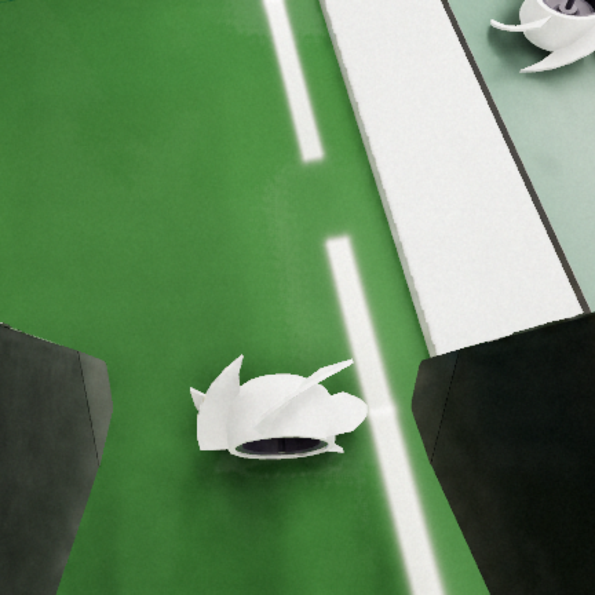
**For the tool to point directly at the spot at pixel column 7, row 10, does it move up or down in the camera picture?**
up

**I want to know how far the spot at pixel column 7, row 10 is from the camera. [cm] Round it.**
around 24cm

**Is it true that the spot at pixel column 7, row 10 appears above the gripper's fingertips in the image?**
yes

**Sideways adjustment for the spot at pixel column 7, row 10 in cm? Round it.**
10cm left

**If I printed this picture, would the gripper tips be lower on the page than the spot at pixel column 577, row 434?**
no

